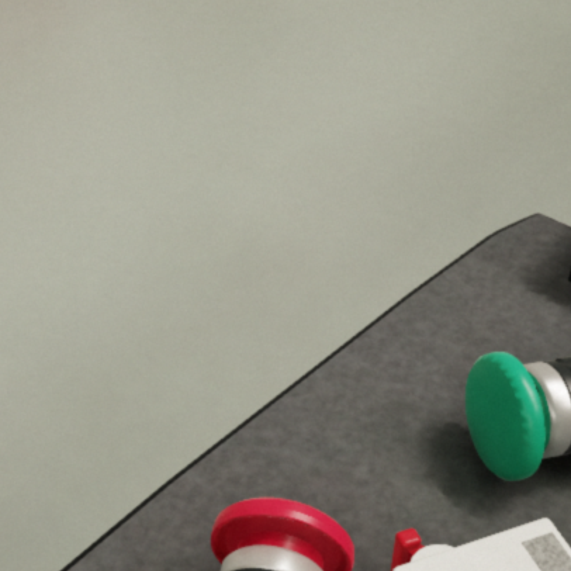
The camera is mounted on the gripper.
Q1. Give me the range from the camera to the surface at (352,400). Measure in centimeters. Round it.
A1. The depth is 35 centimeters.

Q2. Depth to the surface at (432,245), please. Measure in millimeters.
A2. The depth is 1638 millimeters.

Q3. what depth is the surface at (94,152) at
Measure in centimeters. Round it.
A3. Approximately 183 centimeters.

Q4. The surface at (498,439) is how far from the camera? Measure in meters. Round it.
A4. Looks like 0.31 meters.

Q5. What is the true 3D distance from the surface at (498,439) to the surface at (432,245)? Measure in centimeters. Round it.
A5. Approximately 134 centimeters.

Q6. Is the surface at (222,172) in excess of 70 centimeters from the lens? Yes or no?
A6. Yes

